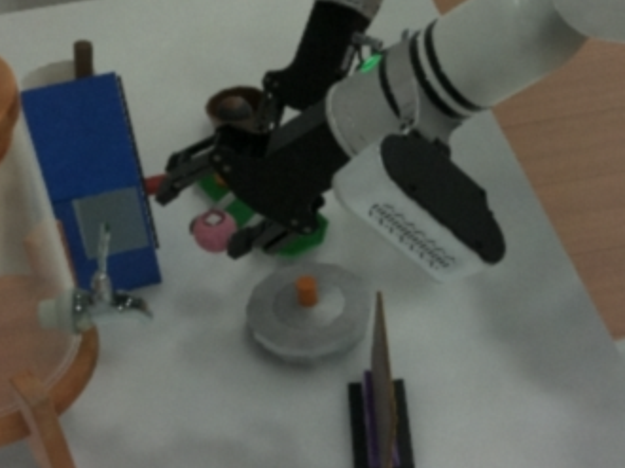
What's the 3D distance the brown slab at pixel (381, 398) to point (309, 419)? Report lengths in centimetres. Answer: 8.0 centimetres
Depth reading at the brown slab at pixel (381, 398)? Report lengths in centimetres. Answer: 86.8 centimetres
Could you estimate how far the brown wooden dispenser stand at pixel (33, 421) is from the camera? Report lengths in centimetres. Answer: 78.4 centimetres
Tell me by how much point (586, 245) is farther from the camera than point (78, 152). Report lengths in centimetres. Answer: 111.9 centimetres
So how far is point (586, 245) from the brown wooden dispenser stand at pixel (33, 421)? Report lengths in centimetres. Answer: 151.2 centimetres
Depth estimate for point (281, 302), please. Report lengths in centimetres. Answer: 98.9 centimetres
